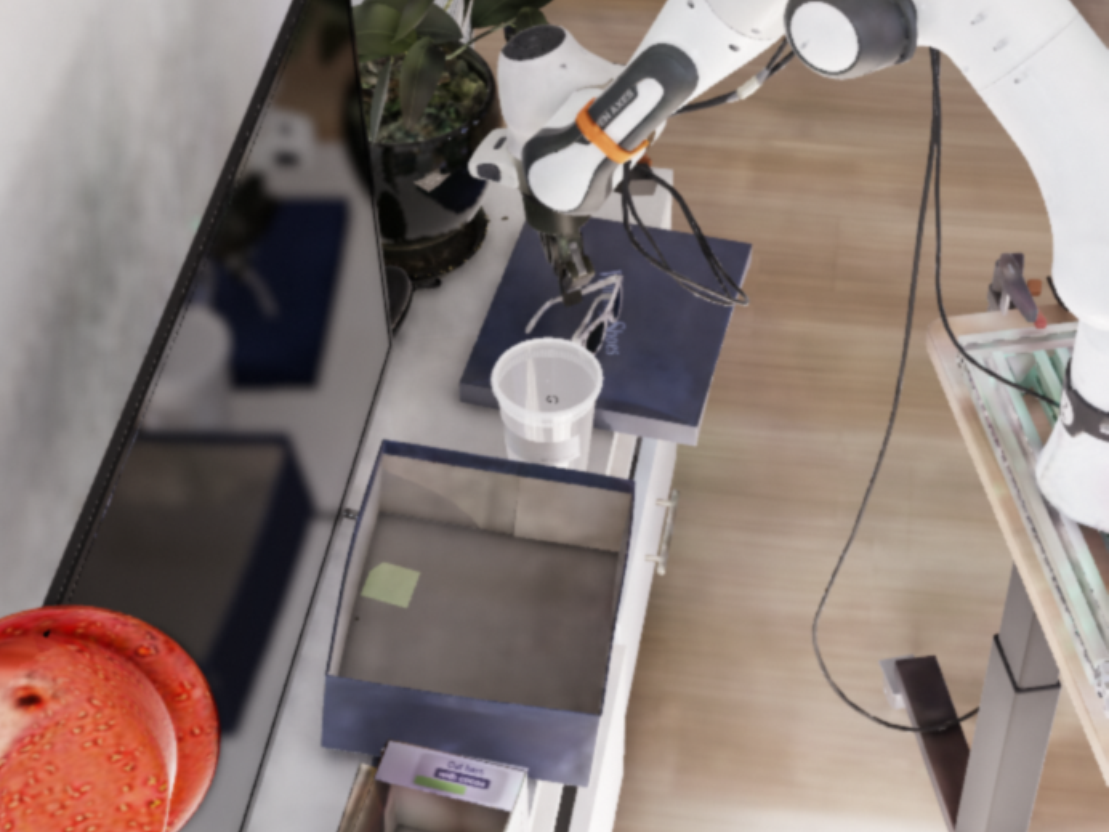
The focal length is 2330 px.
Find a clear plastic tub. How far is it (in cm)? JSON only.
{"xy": [524, 441], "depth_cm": 245.5}
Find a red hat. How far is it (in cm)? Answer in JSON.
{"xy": [8, 710], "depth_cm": 157.4}
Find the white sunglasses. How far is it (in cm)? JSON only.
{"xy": [596, 335], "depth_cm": 259.8}
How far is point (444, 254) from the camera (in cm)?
280.1
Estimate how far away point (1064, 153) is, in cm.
201.2
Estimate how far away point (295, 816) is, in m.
2.244
